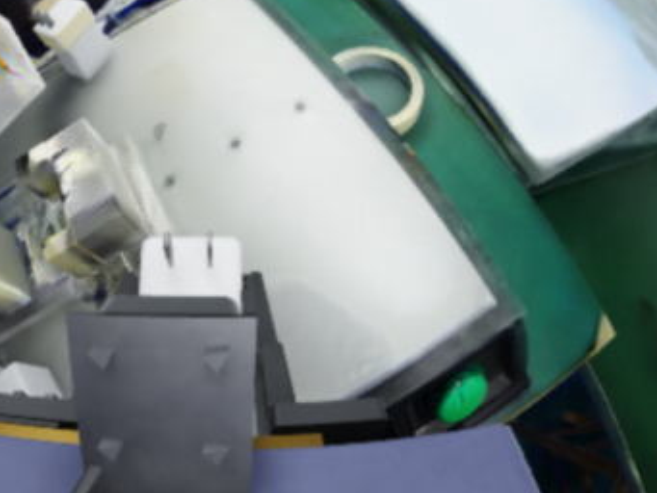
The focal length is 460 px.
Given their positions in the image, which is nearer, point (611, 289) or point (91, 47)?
point (91, 47)

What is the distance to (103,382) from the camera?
5.9 cm

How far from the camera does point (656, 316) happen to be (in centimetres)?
42.8

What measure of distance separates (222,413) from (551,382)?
35.2cm

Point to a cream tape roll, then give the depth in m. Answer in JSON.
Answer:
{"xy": [347, 64], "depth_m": 0.430}

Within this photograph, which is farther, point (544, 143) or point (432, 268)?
point (544, 143)

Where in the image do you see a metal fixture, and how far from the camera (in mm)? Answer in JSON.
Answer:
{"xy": [95, 181], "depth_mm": 245}

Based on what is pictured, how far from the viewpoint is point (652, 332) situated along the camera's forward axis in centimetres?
42.3

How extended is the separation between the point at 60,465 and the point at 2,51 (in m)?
0.160

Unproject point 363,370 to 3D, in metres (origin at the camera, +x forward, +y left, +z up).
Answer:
(0.262, -0.022, -0.071)

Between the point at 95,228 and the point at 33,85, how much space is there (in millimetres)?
100

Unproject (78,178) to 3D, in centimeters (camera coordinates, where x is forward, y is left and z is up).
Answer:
(24.6, 14.8, 4.1)

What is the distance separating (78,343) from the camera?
58mm

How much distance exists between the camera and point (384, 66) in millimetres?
434

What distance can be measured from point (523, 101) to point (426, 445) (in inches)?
16.43

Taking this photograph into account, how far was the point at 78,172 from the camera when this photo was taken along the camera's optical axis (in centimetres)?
24.8

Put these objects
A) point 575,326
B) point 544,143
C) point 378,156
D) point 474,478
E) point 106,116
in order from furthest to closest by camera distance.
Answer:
point 544,143 > point 575,326 > point 106,116 > point 378,156 > point 474,478

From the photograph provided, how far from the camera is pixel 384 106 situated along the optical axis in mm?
427

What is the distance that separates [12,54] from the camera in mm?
146
